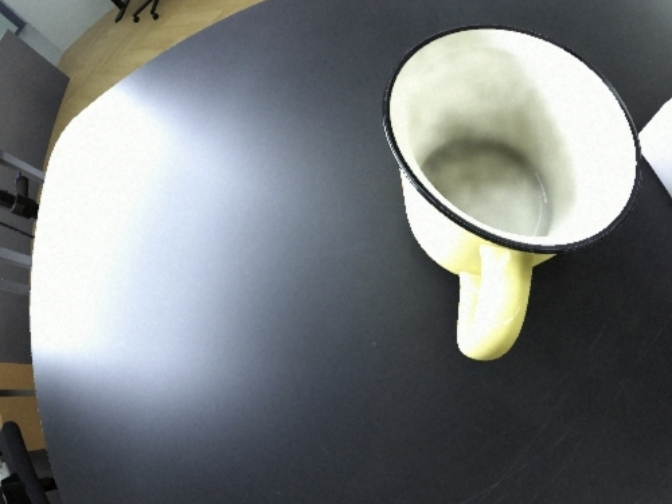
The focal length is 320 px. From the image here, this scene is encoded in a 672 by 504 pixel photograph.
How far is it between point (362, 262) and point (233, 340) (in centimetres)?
9.0

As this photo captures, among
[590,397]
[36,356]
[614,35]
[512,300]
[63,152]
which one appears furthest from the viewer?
[63,152]

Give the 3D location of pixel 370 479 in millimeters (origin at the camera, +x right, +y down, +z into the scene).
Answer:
(19, 124, 144)

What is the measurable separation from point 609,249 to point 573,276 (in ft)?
0.108

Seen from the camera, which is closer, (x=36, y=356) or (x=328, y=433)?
(x=328, y=433)

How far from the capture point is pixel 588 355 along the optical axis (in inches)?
5.18

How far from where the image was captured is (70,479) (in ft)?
0.619

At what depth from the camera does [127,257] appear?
22.1cm

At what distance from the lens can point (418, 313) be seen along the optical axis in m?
0.161

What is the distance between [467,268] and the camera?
0.131m

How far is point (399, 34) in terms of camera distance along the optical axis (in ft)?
0.695

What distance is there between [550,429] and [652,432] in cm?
8.3

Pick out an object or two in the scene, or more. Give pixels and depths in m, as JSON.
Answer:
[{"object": "yellow cup", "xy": [540, 118], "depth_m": 0.124}]

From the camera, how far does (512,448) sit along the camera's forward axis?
13.0 centimetres

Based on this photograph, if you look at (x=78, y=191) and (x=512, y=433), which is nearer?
(x=512, y=433)

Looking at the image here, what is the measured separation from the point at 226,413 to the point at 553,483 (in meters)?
0.199

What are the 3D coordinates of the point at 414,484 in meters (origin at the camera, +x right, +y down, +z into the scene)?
(0.042, 0.125, 0.138)

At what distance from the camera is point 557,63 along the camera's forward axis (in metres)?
0.093
